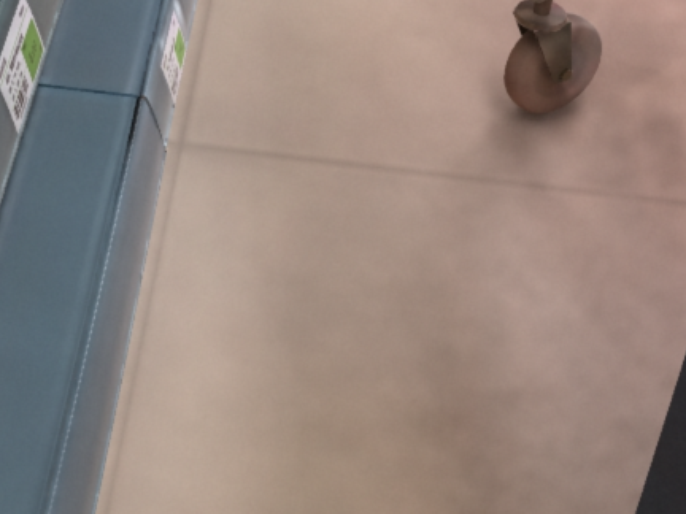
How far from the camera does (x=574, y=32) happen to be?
1.659 metres

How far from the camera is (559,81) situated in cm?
168.4

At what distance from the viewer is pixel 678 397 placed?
0.491 meters

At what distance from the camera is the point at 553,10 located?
1641 millimetres

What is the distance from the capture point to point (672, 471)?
50.8 cm

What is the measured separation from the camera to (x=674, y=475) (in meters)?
0.508
